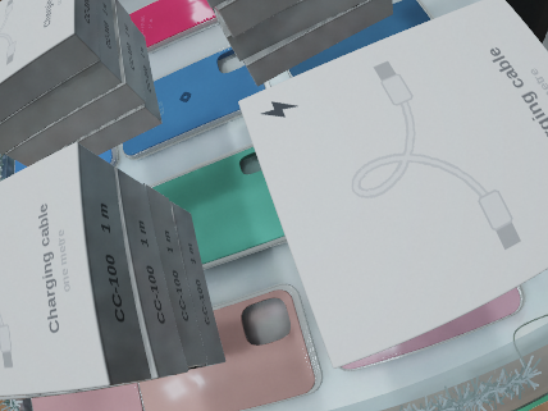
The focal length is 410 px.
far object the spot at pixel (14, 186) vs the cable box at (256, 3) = the cable box at (256, 3)
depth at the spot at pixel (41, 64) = 13.8 centimetres
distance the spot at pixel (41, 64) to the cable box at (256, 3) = 9.1 centimetres
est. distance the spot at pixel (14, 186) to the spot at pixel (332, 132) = 9.7 centimetres
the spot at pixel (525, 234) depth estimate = 7.4 centimetres
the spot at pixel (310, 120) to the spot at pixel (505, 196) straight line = 4.8 centimetres
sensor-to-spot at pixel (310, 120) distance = 9.4 centimetres
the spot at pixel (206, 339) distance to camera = 15.1 centimetres
